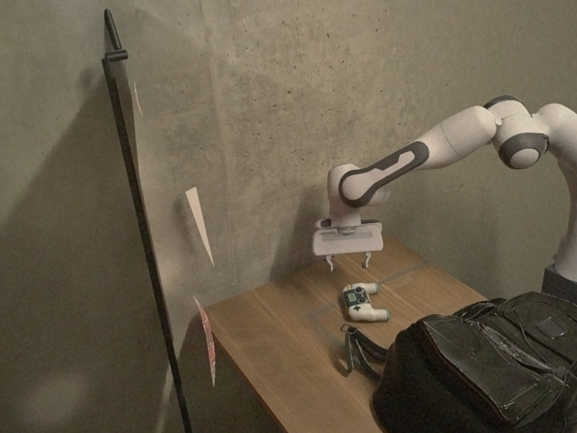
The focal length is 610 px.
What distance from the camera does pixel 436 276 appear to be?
1.881 meters

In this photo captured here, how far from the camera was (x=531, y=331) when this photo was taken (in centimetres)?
144.3

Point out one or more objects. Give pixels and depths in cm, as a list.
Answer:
- white game controller (360, 309): 169.8 cm
- black backpack (522, 355): 136.5 cm

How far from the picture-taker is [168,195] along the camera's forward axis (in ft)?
5.379

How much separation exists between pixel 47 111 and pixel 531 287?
7.152 feet

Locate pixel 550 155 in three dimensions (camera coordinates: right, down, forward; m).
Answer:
(1.020, -0.236, 2.394)

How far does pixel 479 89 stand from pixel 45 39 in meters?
1.392

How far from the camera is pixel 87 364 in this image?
1670mm

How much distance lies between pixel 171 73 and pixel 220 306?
706 millimetres

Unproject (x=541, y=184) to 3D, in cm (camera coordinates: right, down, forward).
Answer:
(100.6, -12.5, 244.1)

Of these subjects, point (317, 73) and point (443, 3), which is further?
point (443, 3)

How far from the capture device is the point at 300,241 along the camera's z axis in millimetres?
1936

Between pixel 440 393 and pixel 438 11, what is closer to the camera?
pixel 440 393

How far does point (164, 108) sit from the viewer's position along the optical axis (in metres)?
1.536

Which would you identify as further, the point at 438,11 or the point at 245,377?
the point at 438,11

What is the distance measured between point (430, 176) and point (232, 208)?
75.2 centimetres

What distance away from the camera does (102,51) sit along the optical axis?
1400mm

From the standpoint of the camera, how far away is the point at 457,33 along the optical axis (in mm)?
1914
